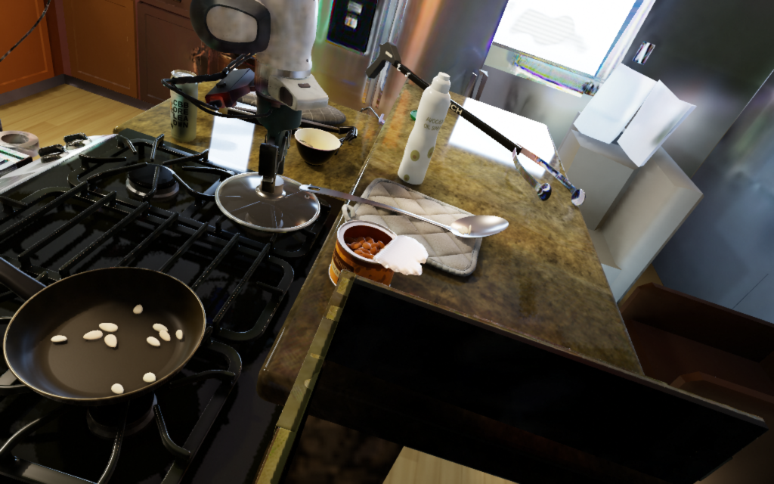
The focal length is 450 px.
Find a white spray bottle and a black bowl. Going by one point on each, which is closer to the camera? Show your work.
White spray bottle: pixel (425, 122), depth ≈ 79.7 cm
Black bowl: pixel (321, 147), depth ≈ 119.9 cm
Depths: 79.7 < 119.9
Closer: white spray bottle
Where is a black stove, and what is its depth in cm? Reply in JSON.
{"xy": [87, 160], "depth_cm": 84.1}
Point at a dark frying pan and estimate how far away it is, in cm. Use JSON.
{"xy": [46, 368], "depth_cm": 50.7}
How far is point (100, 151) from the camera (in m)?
0.957
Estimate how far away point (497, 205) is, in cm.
89.9
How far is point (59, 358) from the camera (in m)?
0.521
